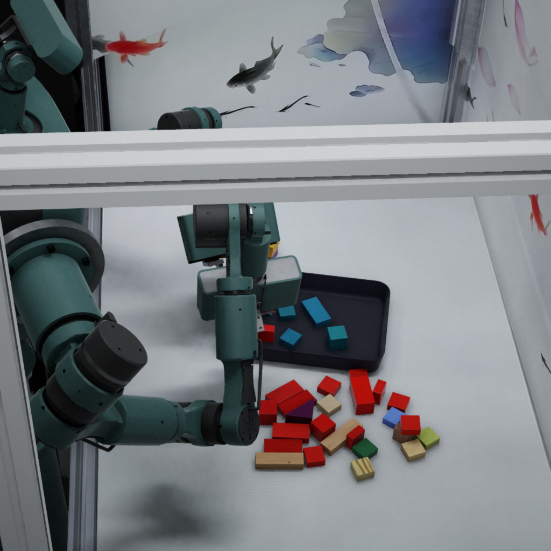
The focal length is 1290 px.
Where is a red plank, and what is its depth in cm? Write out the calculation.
Pixel: (294, 429)
Edges: (272, 431), (309, 434)
Size in pixels = sqrt((309 - 272)^2 + (434 - 431)^2) = 37 px
True size: about 5.9 cm
Distance from the camera = focal length * true size / size in pixels = 1290 * 5.9 / 37 = 205.7 cm
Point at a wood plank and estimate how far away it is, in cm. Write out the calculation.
Pixel: (296, 458)
Edges: (255, 461), (304, 461)
Size in pixels = 304 - 255 = 49 px
True size: about 7.6 cm
Distance from the camera = focal length * true size / size in pixels = 1290 * 7.6 / 49 = 200.1 cm
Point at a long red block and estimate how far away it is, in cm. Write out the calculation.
Pixel: (364, 401)
Edges: (357, 376), (366, 414)
Size in pixels = sqrt((366 - 357)^2 + (414 - 376)^2) = 39 px
True size: about 6.4 cm
Distance from the camera = focal length * true size / size in pixels = 1290 * 6.4 / 39 = 211.7 cm
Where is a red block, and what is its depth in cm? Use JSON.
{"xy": [414, 429], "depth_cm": 201.8}
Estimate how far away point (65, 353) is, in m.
1.547
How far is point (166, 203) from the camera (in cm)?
93.7
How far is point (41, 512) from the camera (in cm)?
120.5
